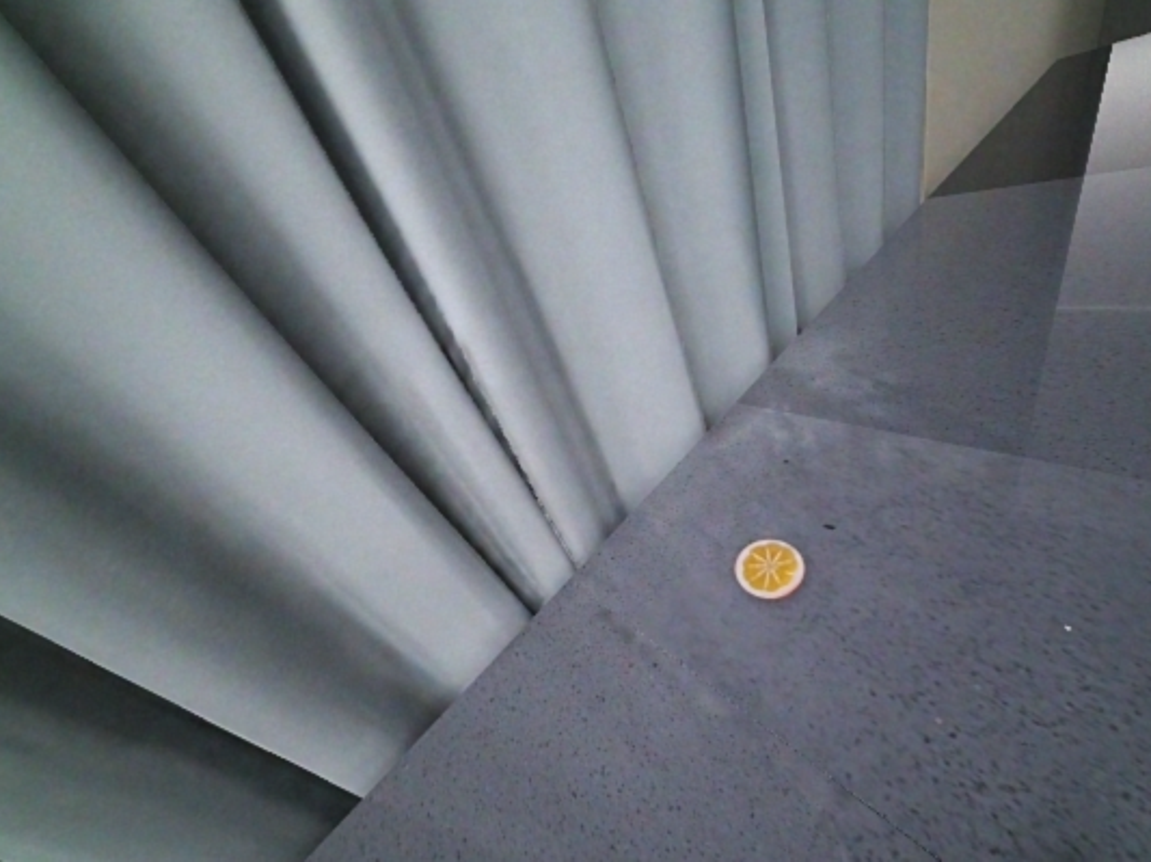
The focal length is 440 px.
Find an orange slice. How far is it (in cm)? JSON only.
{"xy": [780, 580], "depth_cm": 35.1}
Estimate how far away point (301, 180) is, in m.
0.24
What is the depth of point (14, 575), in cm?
20.2
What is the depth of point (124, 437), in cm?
23.8
